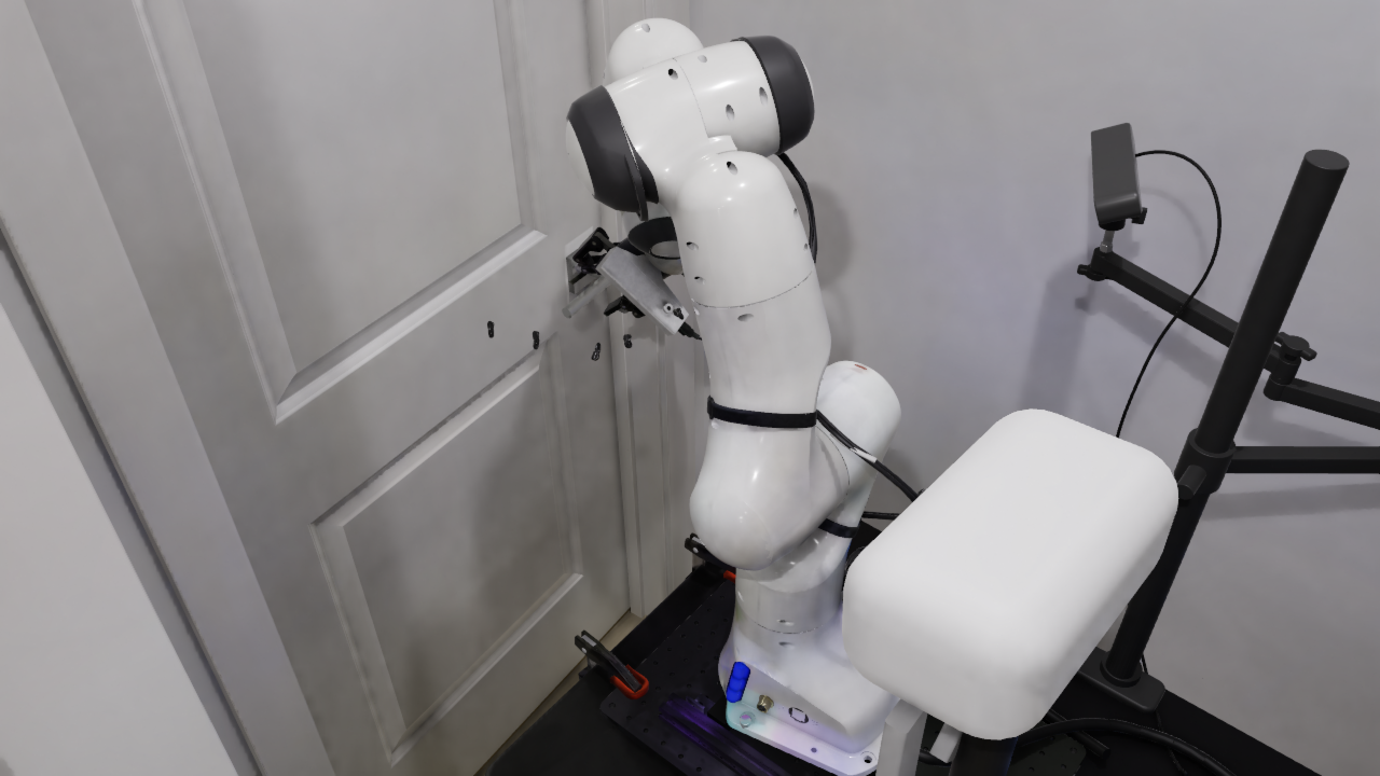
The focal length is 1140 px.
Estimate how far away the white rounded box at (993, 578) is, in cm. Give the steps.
Actual size ~ 18.2 cm
Edge pixels: (884, 725), (1103, 432)
Size in pixels = sqrt((1103 - 884)**2 + (725 - 432)**2) = 366 px
Distance from the camera = focal length * actual size / size in pixels = 1140 * 18.2 / 366 = 56.7 cm
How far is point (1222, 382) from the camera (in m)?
1.045
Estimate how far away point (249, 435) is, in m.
1.352
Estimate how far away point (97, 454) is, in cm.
108.2
